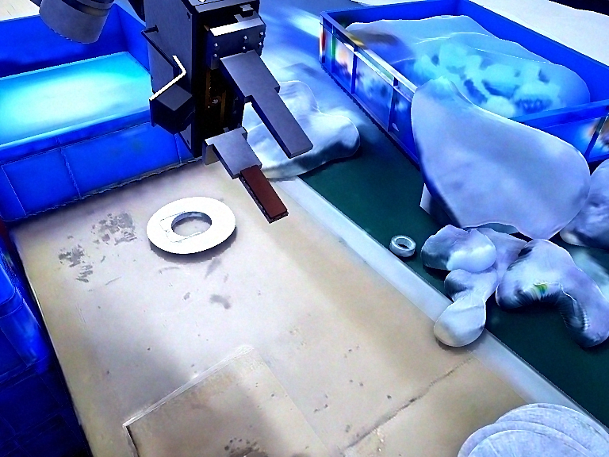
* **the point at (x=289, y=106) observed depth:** 880 millimetres
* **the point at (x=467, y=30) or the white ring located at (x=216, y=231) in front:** the white ring located at (x=216, y=231)
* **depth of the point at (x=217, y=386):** 494 millimetres
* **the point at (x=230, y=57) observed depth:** 296 millimetres
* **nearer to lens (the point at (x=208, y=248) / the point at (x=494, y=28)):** the point at (x=208, y=248)
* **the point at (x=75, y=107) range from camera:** 993 millimetres
